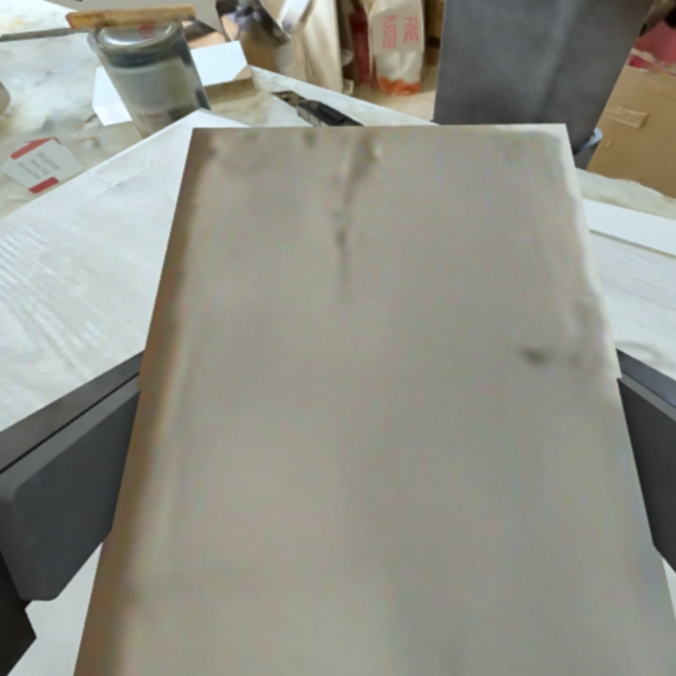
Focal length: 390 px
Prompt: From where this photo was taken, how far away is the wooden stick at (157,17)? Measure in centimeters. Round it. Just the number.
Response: 31

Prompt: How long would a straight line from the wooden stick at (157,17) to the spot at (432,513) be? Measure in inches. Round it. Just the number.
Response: 16

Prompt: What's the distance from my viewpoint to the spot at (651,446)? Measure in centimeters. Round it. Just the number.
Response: 4

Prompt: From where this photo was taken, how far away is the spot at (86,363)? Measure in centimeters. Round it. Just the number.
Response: 19

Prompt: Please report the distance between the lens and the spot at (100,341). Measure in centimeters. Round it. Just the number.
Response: 19

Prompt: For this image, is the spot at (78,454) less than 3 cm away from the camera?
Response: no

